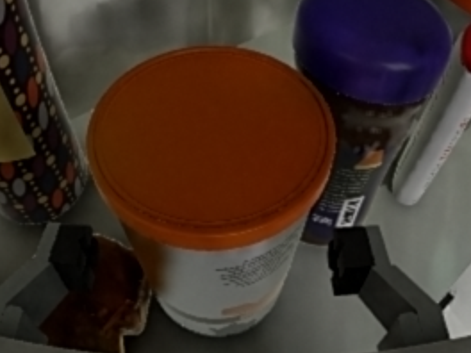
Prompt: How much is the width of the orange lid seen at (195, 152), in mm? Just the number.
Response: 73

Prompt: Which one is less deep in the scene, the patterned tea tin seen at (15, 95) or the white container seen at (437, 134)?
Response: patterned tea tin

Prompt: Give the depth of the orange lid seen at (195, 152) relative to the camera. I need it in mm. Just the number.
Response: 114

